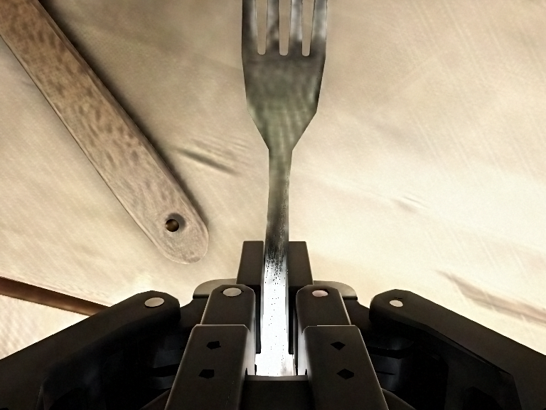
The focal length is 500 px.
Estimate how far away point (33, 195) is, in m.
0.23
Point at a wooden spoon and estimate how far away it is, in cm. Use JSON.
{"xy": [56, 65], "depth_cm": 20.2}
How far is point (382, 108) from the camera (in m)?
0.22
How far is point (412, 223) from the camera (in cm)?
23.4
